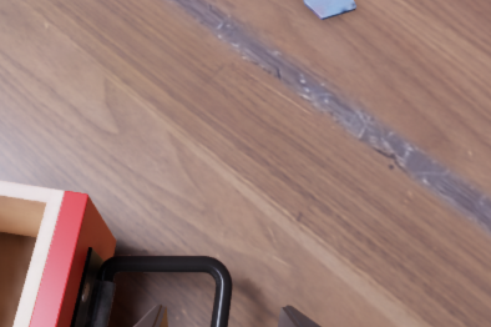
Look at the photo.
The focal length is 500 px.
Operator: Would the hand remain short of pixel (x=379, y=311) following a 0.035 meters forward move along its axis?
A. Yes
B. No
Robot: A.
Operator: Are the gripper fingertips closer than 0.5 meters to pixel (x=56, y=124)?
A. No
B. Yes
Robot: B.
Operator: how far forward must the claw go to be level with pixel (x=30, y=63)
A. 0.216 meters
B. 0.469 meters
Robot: A.
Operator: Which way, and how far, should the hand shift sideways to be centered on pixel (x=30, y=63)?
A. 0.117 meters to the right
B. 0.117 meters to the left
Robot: B.
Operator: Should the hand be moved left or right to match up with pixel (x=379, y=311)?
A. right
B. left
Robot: A.
